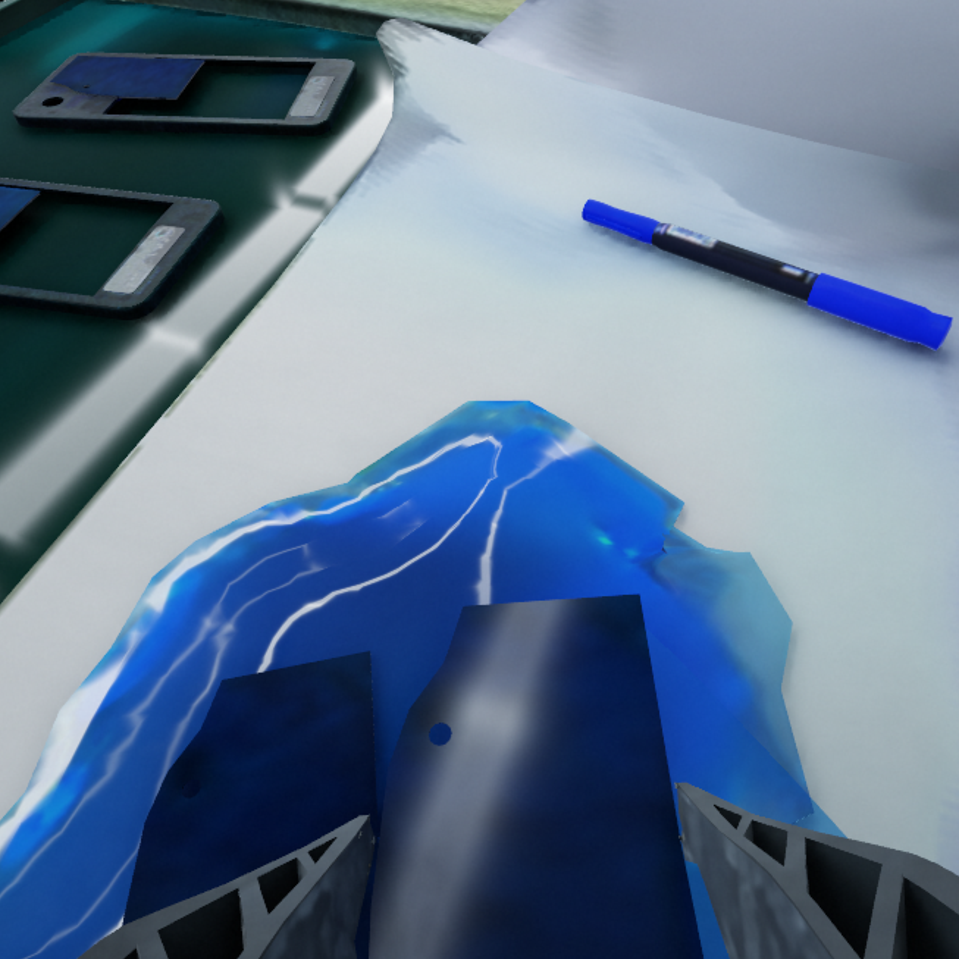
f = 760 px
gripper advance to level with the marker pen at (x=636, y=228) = 17.5 cm
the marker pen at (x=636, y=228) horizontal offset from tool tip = 4.6 cm to the right
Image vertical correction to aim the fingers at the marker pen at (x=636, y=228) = up
